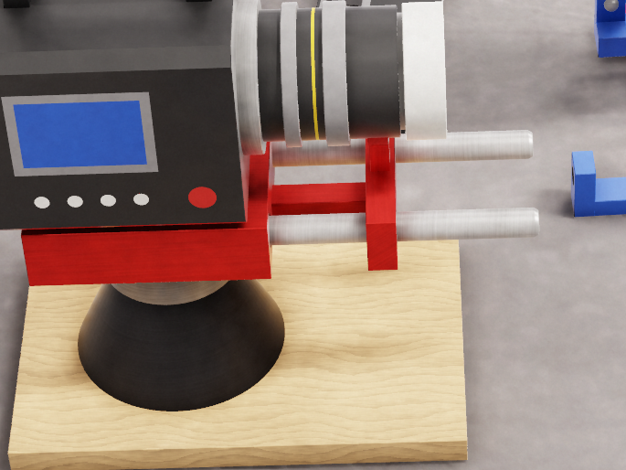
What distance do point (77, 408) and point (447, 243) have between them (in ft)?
0.604

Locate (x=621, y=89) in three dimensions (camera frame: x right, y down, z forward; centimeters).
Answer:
(14.8, -7.0, 128.0)

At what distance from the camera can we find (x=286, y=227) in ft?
3.515

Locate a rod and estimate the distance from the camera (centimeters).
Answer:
[448,220], 106.9 centimeters

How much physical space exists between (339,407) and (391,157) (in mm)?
109

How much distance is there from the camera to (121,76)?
1004mm

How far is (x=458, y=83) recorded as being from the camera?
1.290 metres

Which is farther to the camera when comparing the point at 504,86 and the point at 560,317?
the point at 504,86

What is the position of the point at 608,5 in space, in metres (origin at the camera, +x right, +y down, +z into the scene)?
(0.139, -0.108, 1.263)

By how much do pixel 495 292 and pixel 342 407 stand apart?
0.347 feet

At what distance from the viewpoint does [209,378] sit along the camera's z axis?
3.665 feet

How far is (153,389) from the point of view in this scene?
3.667 feet

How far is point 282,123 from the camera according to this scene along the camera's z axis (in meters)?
1.037

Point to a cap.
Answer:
[416, 64]

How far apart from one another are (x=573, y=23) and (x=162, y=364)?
0.322 metres

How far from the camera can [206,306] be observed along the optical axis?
1109mm

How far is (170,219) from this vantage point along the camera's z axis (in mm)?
1053

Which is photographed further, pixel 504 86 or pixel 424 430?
pixel 504 86
